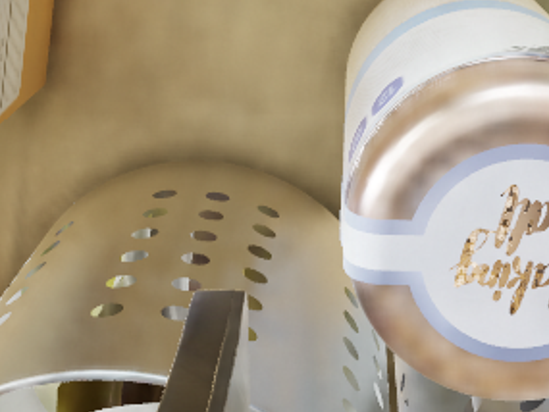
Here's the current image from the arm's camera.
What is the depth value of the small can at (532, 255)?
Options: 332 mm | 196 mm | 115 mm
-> 196 mm
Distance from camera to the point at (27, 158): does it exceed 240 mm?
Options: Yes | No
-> Yes
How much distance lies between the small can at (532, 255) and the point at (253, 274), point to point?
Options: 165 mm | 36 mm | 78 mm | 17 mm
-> 165 mm
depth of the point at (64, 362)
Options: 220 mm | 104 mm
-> 220 mm
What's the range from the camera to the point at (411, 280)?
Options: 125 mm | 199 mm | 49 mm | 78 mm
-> 199 mm
